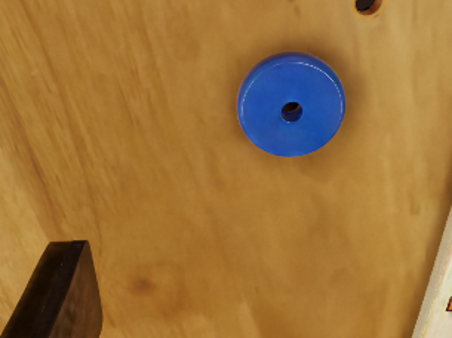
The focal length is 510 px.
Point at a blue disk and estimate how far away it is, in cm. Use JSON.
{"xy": [328, 94], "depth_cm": 17.3}
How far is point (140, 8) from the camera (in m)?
0.171
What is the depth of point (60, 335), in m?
0.076
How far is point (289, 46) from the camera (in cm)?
17.7
